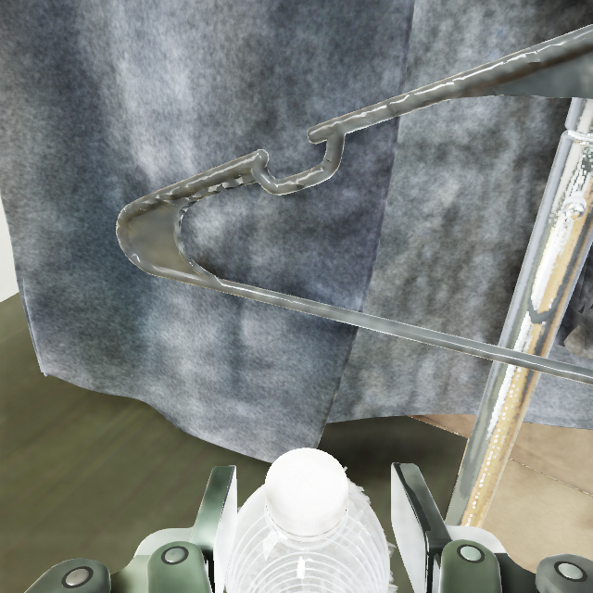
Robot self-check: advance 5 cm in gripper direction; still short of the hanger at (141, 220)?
yes
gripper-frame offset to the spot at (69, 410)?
left: 21.8 cm, then down: 9.4 cm, then forward: 28.0 cm
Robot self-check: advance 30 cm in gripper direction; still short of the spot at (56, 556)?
no
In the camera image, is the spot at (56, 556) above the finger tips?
no
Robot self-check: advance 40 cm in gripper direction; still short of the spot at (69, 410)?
no
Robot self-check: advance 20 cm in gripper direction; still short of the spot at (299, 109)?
no
